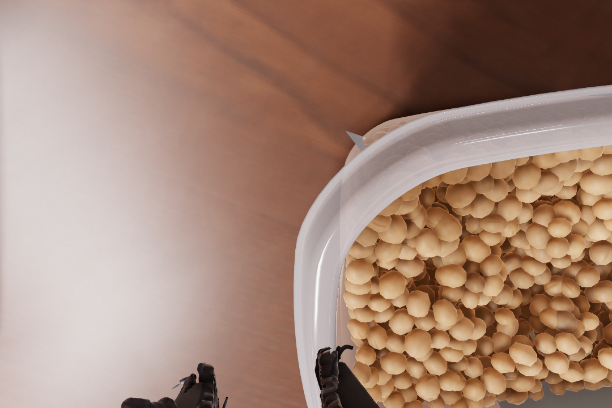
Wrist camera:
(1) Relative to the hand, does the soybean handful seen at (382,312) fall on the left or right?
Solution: The answer is right.
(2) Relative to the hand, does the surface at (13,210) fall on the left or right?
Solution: The answer is left.
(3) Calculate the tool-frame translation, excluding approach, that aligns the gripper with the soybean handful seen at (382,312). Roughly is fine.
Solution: You'd move 0.04 meters to the right and 0.02 meters down.
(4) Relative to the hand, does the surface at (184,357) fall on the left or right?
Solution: The answer is left.
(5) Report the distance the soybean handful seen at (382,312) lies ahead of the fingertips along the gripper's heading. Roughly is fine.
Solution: 0.05 meters ahead.
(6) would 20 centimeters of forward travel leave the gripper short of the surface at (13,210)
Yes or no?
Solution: no
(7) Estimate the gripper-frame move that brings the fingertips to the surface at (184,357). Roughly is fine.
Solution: Using the gripper's own axes, the move from the fingertips to the surface at (184,357) is 0.03 meters to the left, 0.08 meters down and 0.11 meters forward.
